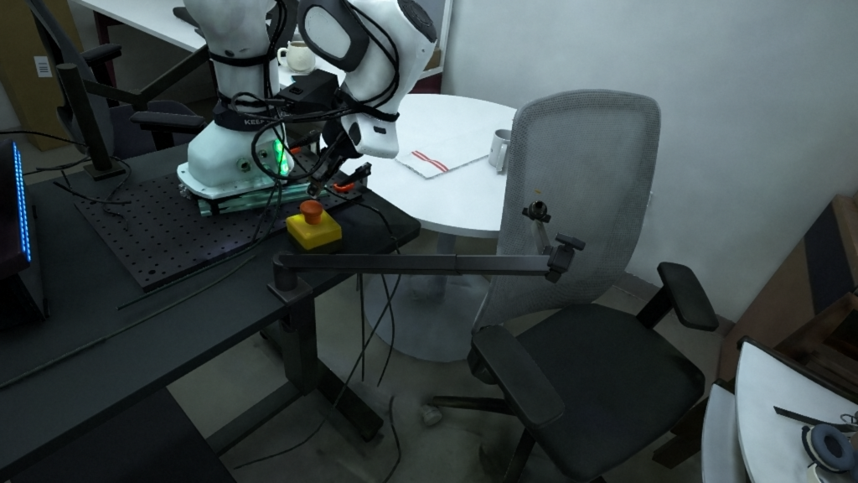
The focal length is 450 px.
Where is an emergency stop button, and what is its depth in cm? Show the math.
Pixel: (318, 224)
Edges: (295, 248), (331, 217)
Span in the image = sqrt((331 - 295)^2 + (248 - 217)^2) = 48 px
Actual span: about 8.8 cm
Distance from the camera = focal length * actual span / span in the image = 450 * 8.8 / 48 = 82.5 cm
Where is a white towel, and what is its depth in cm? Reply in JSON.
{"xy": [423, 160], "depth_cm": 133.1}
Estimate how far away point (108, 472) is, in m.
1.089
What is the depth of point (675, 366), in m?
1.190
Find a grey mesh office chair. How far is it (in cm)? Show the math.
Pixel: (591, 150)
Edges: (545, 452), (657, 103)
Span in the image = sqrt((657 - 545)^2 + (452 - 103)^2) = 367 px
Actual span: about 85.5 cm
Distance from the camera = focal length * actual span / span in the image = 450 * 85.5 / 367 = 104.8 cm
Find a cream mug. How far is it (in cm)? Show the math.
Pixel: (303, 63)
Edges: (277, 57), (314, 57)
Span in the image = 314 - 277 = 37 px
Actual span: about 14.3 cm
Distance from the camera = focal length * actual span / span in the image = 450 * 14.3 / 37 = 173.9 cm
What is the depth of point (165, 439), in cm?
116.6
